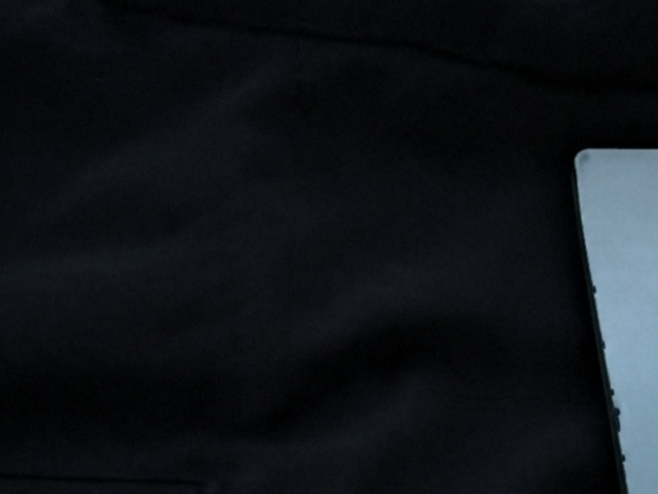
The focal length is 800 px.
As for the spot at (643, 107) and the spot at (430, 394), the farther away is the spot at (643, 107).
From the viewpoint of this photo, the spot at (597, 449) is 0.209 meters away.
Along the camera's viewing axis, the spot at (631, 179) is 0.244 meters out.
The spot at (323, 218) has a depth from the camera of 0.234 meters.
